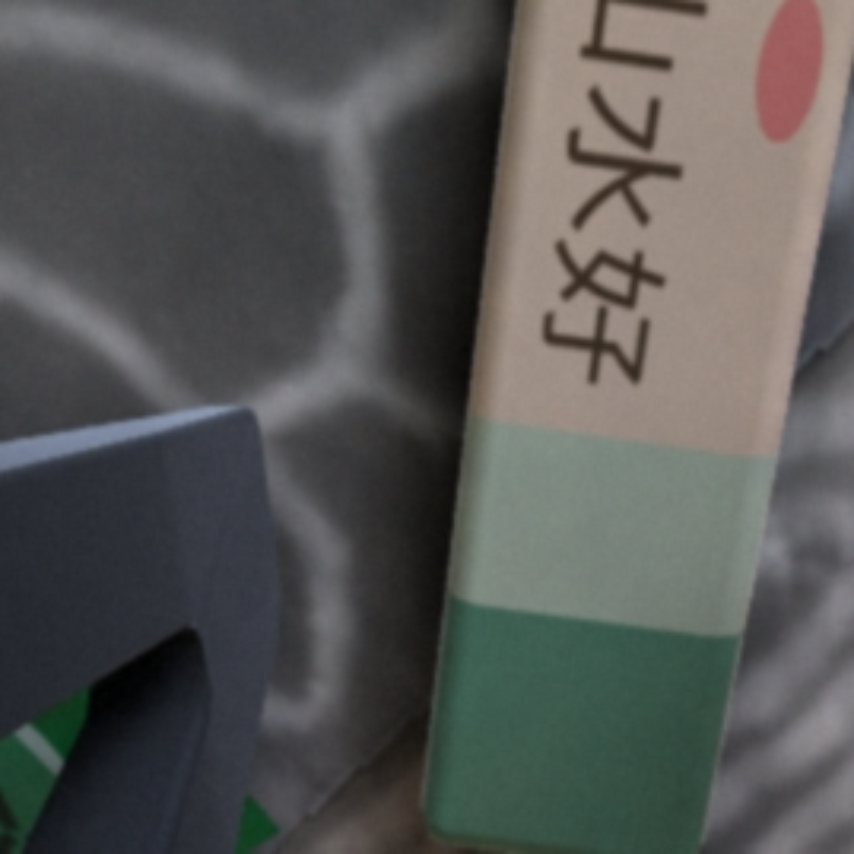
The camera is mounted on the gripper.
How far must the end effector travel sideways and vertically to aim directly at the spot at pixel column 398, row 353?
left 0.014 meters, up 0.002 meters
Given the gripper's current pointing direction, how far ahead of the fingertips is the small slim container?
0.008 meters
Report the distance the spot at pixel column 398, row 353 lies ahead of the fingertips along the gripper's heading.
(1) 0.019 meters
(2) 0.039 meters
1
